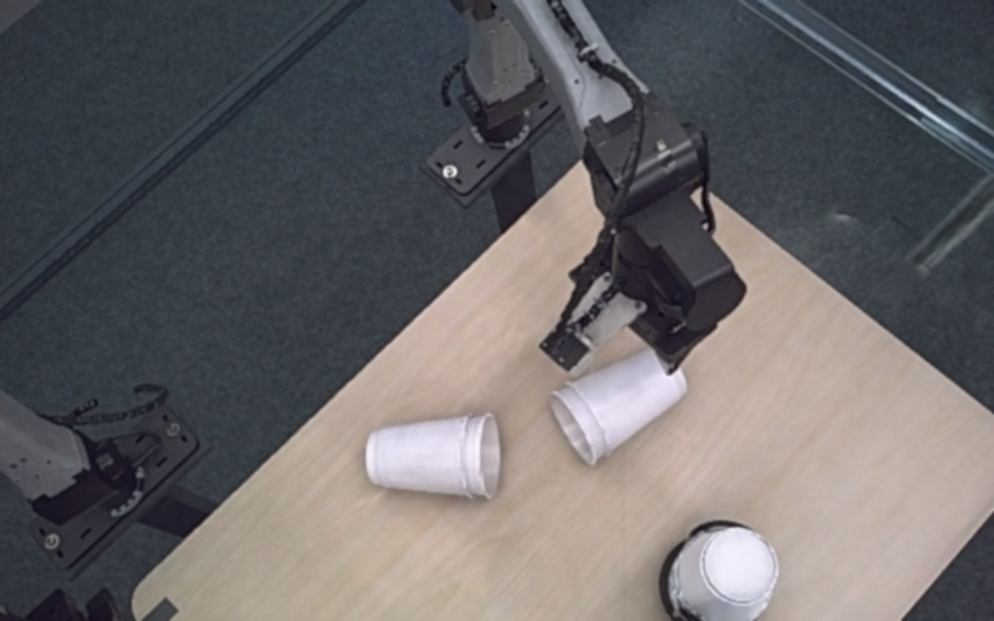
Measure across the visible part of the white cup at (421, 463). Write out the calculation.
True size ≈ 7.1 cm
Opposite edges: (421, 422), (421, 490)
Apparent size = 490 - 422 = 68 px
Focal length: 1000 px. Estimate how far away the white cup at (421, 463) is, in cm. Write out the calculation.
Distance = focal length · true size / apparent size = 1000 · 7.1 / 68 = 104.4 cm
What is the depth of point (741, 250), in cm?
116.2
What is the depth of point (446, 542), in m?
1.08
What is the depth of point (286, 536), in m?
1.10
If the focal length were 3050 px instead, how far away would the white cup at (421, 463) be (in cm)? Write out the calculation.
Distance = focal length · true size / apparent size = 3050 · 7.1 / 68 = 318.5 cm
